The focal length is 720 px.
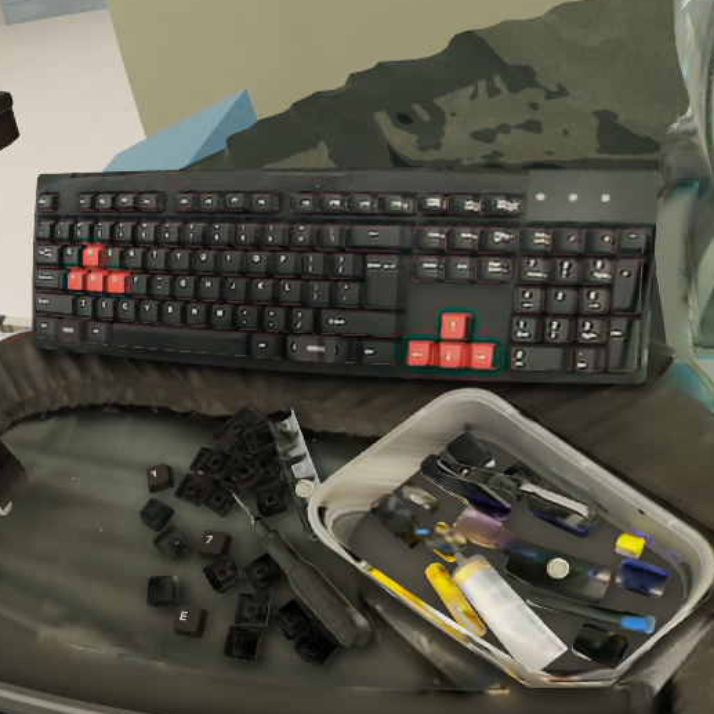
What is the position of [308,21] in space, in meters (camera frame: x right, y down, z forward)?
(-0.078, -0.424, 0.856)

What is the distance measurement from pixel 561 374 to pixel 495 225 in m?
0.098

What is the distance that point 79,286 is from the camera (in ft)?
1.633

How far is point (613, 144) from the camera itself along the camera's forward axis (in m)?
0.501

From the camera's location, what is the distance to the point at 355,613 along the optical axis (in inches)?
13.20

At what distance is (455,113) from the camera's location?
1.674 ft

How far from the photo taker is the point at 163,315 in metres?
0.479

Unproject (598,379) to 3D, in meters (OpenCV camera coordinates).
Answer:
(0.142, 0.015, 0.408)

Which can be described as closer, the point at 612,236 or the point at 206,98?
the point at 612,236

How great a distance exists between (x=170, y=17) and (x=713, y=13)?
0.794 meters

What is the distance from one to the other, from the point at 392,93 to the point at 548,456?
0.288m

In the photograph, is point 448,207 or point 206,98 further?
point 206,98

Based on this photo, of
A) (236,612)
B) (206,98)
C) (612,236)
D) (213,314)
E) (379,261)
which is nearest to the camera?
(236,612)

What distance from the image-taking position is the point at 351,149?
56.2 cm

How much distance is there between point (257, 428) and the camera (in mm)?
429

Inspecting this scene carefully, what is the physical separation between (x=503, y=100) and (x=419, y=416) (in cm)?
24.9

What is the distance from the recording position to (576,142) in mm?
497
